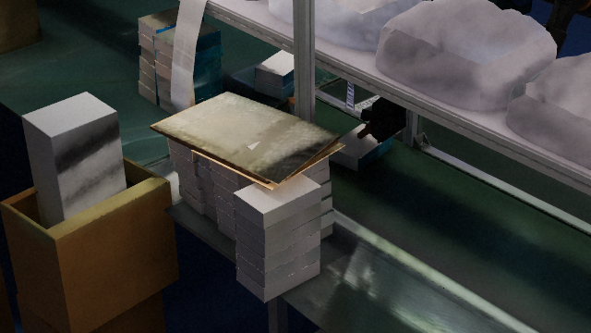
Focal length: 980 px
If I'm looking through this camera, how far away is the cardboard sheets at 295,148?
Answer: The photo places the cardboard sheets at 295,148 at a depth of 2.32 meters.
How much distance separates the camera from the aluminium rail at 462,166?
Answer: The camera sees the aluminium rail at 462,166 at a depth of 2.77 meters.
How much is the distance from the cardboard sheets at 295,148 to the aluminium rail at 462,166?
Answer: Between the cardboard sheets at 295,148 and the aluminium rail at 462,166, the distance is 0.65 meters.
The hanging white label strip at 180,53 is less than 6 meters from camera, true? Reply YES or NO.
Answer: YES.
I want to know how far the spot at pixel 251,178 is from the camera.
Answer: From the lens, the spot at pixel 251,178 is about 2.25 meters away.
